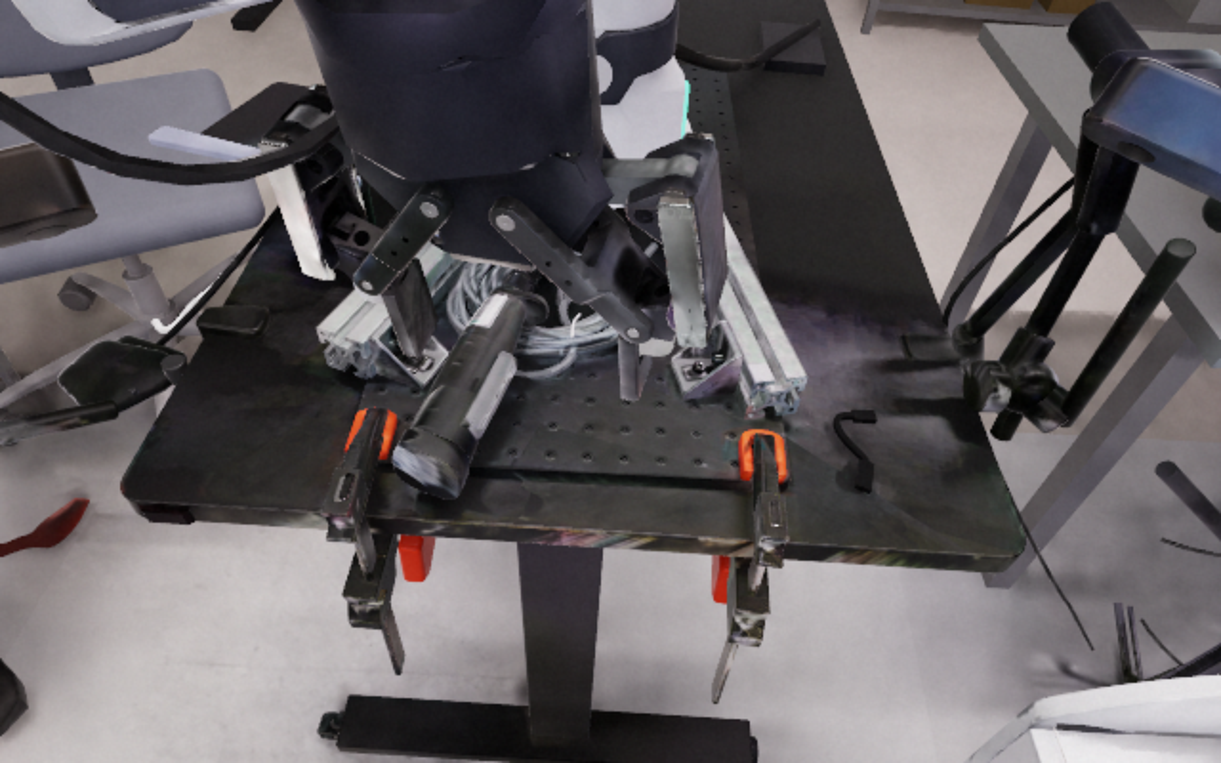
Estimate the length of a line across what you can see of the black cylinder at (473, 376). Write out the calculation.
Actual size: about 4.7 cm
Edge pixels: (444, 362), (505, 392)
Apparent size = sqrt((505 - 444)^2 + (392 - 362)^2) = 68 px
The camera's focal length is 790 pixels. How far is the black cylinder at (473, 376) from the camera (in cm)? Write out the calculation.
Distance = focal length * actual size / apparent size = 790 * 4.7 / 68 = 54.6 cm
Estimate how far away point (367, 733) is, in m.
1.05
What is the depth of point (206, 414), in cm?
56.2
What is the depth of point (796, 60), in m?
0.96
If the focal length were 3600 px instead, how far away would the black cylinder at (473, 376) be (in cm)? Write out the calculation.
Distance = focal length * actual size / apparent size = 3600 * 4.7 / 68 = 248.8 cm
